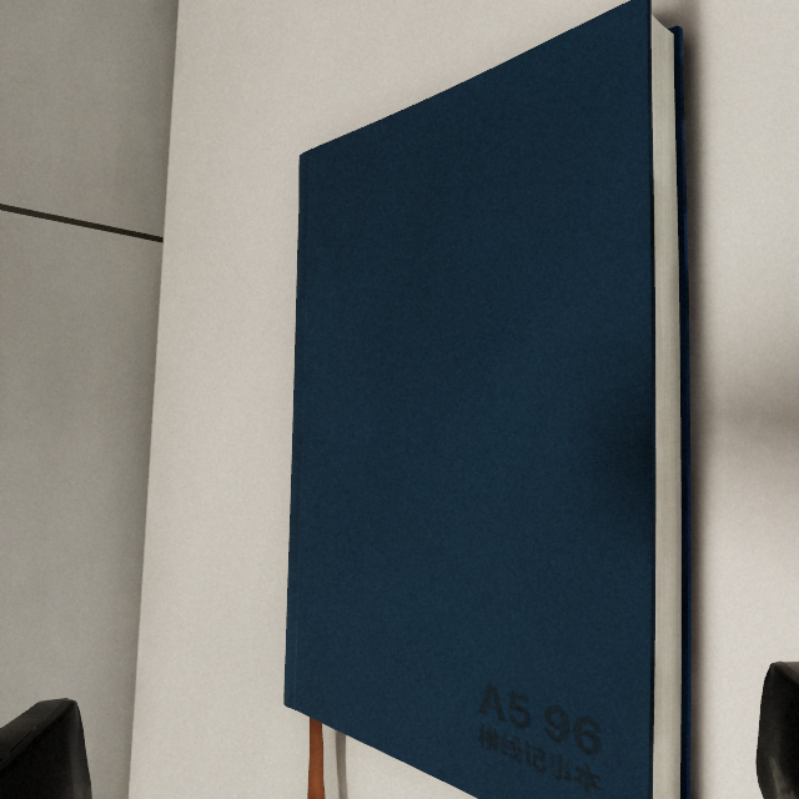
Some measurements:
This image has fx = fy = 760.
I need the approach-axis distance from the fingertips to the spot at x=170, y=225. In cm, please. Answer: 31.9 centimetres
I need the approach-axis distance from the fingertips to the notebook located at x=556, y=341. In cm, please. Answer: 9.9 centimetres
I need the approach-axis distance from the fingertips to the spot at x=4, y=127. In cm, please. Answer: 28.5 centimetres
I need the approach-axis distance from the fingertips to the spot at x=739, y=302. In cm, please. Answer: 8.7 centimetres
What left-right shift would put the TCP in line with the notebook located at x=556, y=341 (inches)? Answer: Right: 1.5 inches
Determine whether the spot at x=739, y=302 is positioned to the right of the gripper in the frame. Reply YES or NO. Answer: YES
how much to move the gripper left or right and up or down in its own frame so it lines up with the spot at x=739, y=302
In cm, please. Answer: Right: 8.1 centimetres / up: 5.6 centimetres
